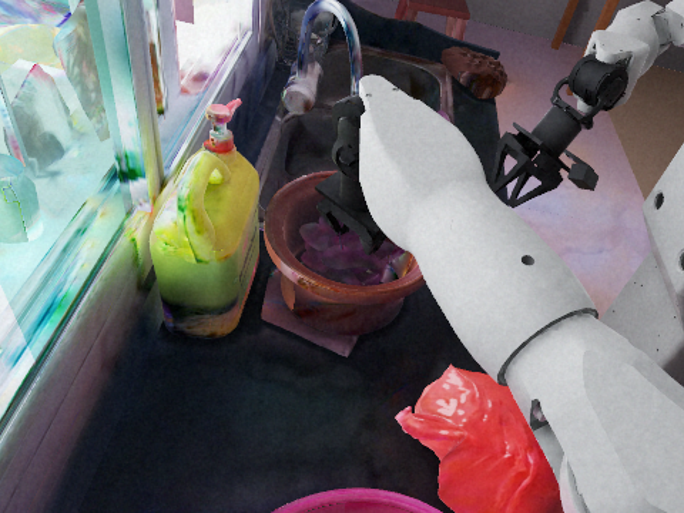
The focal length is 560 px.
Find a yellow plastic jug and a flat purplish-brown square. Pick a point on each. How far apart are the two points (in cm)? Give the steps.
Yellow plastic jug: pixel (194, 275), depth: about 69.7 cm
Flat purplish-brown square: pixel (270, 311), depth: about 85.6 cm
Offset across the image: about 7.8 cm
Depth offset = 85.6 - 69.7 = 15.9 cm
Straight-line distance = sqrt(offset across the image^2 + depth offset^2) = sqrt(7.8^2 + 15.9^2) = 17.7 cm
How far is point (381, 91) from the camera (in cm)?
55.8
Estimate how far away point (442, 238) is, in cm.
45.2
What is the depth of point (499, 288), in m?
0.411
